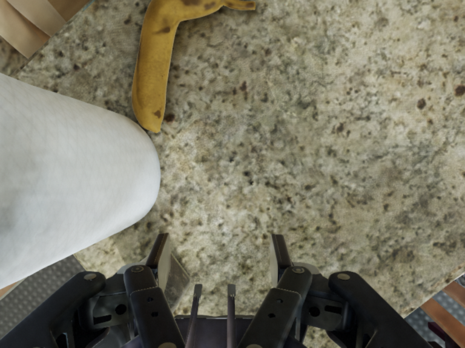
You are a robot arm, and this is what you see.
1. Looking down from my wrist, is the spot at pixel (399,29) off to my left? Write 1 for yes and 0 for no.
0
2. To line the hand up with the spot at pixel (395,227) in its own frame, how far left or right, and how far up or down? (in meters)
Move the gripper 0.181 m right and 0.072 m down.
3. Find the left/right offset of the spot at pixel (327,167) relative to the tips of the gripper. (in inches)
4.3 in right, more or less.
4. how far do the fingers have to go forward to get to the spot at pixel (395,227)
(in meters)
Around 0.193 m forward.
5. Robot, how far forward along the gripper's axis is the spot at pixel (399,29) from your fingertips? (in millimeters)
243 mm ahead.
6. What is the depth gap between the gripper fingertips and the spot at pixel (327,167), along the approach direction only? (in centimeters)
21.4 cm forward.
